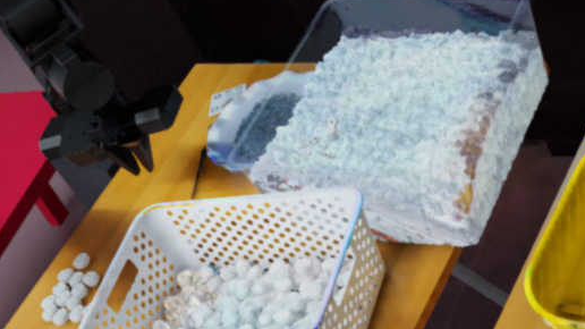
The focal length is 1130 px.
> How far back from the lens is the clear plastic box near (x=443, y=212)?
Measured from the camera, the clear plastic box near (x=443, y=212) is 3.9 feet away.
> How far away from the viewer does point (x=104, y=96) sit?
The camera is separated from point (x=104, y=96) by 4.1 feet.
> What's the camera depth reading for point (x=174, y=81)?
By my estimate, point (x=174, y=81) is 8.0 feet from the camera.
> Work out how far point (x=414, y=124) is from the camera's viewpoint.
Point (x=414, y=124) sits 4.2 feet from the camera.
